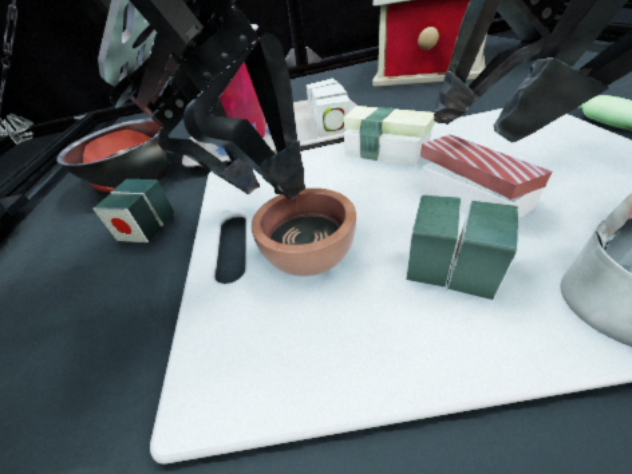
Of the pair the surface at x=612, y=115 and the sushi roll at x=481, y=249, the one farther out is the surface at x=612, y=115.
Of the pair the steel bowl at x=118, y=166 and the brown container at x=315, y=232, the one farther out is the steel bowl.
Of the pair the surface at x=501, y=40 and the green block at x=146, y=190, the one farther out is the surface at x=501, y=40.
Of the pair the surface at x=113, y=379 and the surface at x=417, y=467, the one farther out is the surface at x=113, y=379.
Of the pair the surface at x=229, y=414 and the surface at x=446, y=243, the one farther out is the surface at x=446, y=243.
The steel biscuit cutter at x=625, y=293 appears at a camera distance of one hundred thirty-two millimetres.
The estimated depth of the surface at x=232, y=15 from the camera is one hundred twenty-six millimetres.
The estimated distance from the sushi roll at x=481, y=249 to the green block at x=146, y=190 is two hundred forty-six millimetres.
